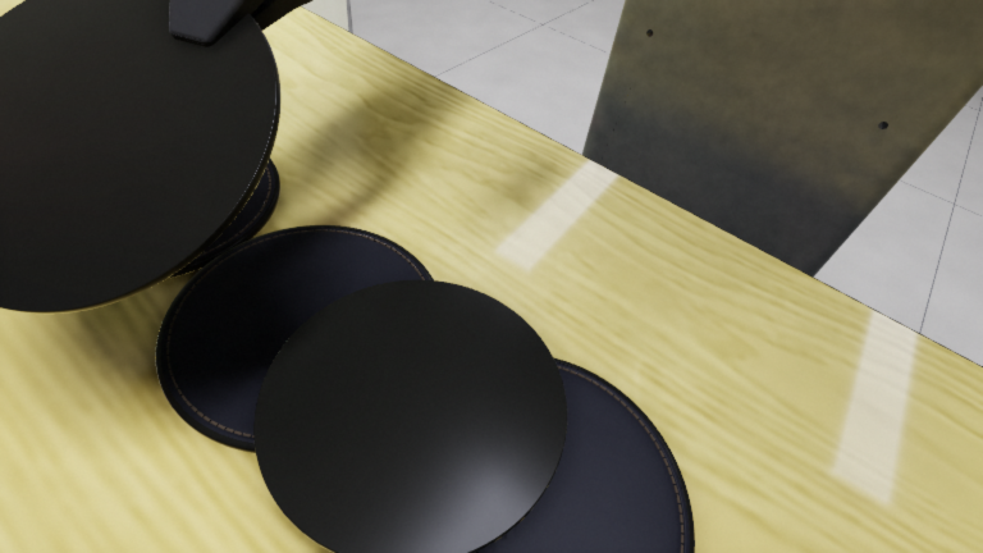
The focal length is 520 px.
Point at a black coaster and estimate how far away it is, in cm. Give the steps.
Location: (374, 392)
Edge pixels: (255, 416), (567, 416)
Apparent span = 567 - 255 = 312 px
Real span ~ 11.2 cm
Distance = focal length * real span / apparent span = 520 * 11.2 / 312 = 18.7 cm
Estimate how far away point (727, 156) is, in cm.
32.8
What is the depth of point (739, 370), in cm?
22.6
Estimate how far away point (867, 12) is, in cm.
24.7
